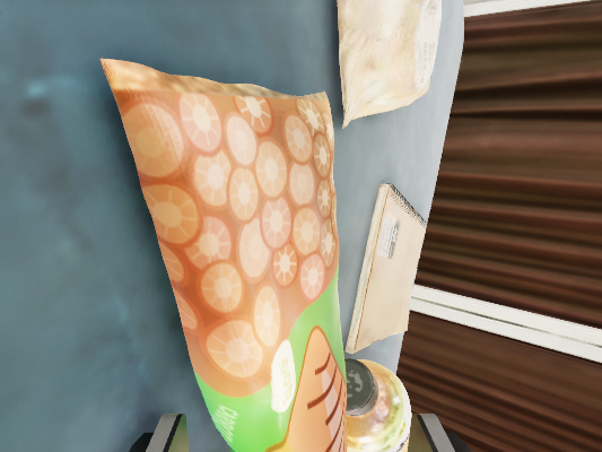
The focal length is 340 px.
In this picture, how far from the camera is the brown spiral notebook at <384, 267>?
33.5 centimetres.
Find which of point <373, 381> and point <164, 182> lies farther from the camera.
Point <373, 381>.
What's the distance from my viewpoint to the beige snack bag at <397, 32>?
19.4 centimetres.
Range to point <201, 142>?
8.5 centimetres.
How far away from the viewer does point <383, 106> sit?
25.0 centimetres.
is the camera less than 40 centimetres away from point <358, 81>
Yes.
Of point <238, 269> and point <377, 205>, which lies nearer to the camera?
Point <238, 269>.
